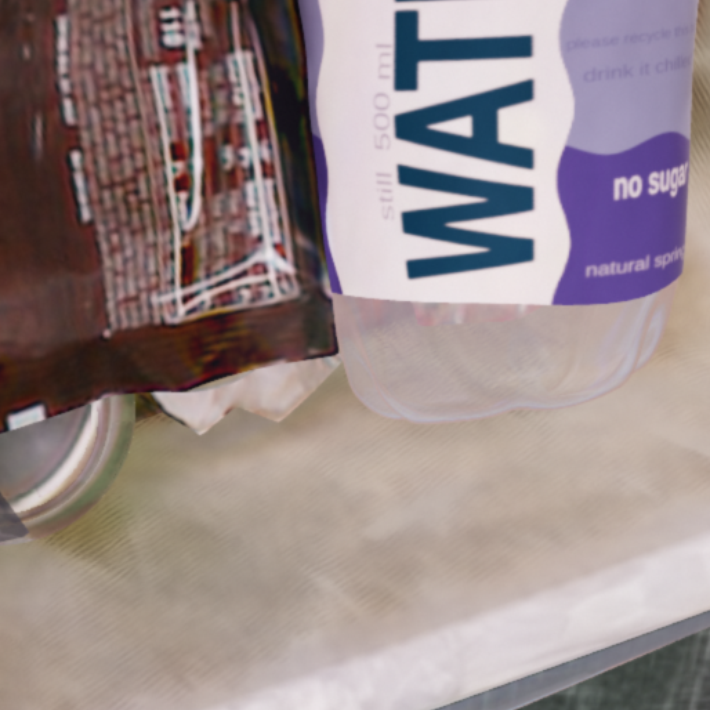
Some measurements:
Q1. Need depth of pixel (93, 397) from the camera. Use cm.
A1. 22.9 centimetres

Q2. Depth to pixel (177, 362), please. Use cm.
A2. 24.1 centimetres

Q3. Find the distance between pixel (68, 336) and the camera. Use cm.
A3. 22.3 centimetres

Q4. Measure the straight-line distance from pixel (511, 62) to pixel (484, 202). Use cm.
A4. 2.3 centimetres

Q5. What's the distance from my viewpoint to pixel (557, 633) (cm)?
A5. 21.6 centimetres

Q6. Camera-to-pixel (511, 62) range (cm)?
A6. 20.6 centimetres

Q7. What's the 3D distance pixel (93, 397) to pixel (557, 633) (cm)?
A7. 9.4 centimetres

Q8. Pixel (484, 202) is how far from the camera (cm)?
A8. 21.3 centimetres

